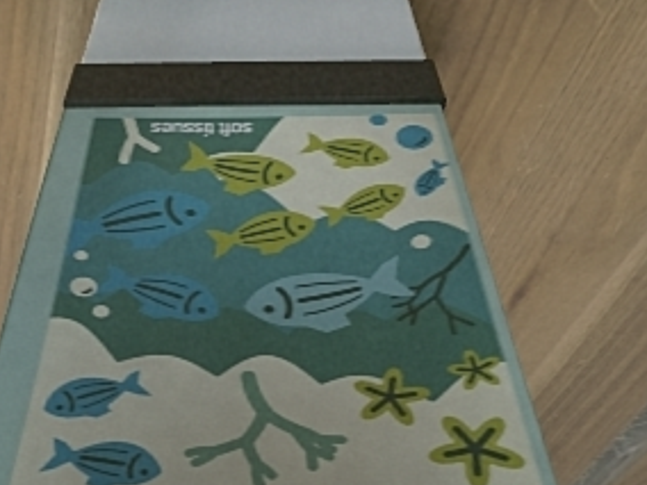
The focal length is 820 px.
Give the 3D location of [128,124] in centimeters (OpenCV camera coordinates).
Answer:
(-5.7, -3.4, 23.1)

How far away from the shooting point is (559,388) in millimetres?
491

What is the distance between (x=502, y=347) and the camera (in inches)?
7.11

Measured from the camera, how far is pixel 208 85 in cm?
24.0

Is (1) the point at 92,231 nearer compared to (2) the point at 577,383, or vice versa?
(1) the point at 92,231

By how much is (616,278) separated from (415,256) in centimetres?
25.5

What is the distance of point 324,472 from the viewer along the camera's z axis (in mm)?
158

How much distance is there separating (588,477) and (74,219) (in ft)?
1.492

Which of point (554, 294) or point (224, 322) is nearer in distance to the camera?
point (224, 322)

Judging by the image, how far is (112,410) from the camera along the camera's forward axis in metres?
0.166

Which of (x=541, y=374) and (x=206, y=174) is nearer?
(x=206, y=174)

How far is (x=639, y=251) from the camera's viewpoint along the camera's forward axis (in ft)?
1.358

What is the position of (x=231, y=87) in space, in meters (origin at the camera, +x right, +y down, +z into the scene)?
(-0.028, -0.046, 0.240)

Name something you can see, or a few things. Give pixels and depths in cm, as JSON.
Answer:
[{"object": "tissue box", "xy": [194, 392], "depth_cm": 17.3}]

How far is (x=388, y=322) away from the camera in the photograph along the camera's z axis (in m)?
0.190

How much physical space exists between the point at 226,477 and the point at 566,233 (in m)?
0.283

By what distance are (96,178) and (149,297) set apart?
0.142 ft

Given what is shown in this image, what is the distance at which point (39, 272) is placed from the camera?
18.9 cm
